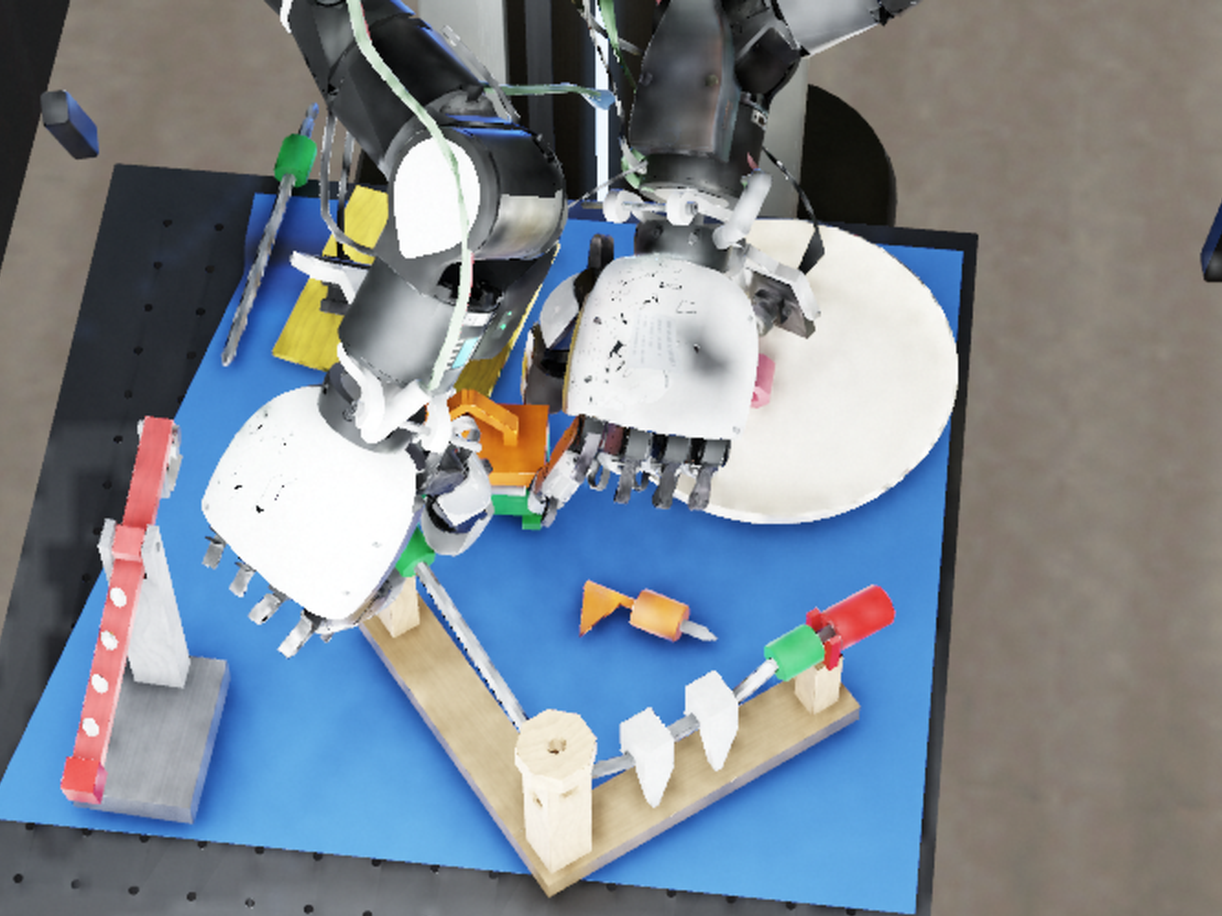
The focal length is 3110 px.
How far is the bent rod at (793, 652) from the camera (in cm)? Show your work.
Physical size: about 5.6 cm
Endpoints: (734, 687), (833, 630)
Size in the image = sqrt((833 - 734)^2 + (687 - 630)^2) = 114 px
Distance = focal length * physical size / size in the image = 3110 * 5.6 / 114 = 152.8 cm
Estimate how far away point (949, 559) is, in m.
1.649
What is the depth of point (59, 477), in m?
1.699
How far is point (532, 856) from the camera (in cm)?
155.6
